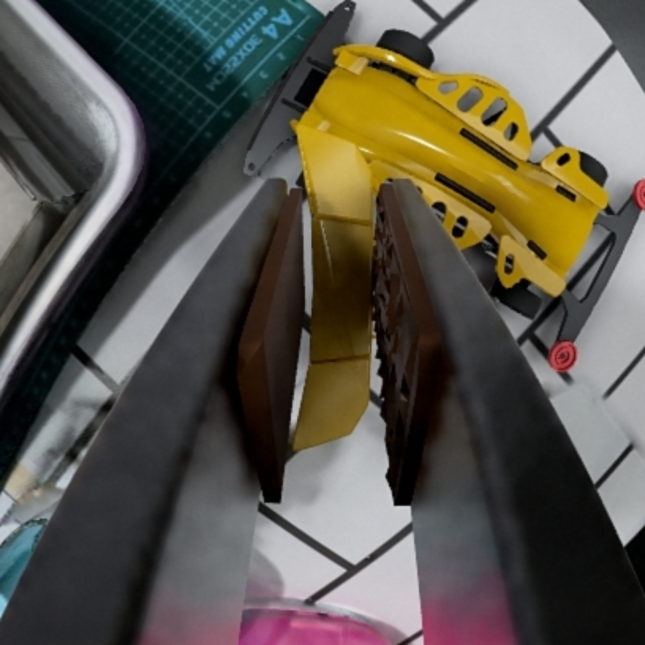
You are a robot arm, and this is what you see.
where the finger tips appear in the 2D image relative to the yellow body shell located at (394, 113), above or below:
below
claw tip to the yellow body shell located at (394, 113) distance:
7.5cm
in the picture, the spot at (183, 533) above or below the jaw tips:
below
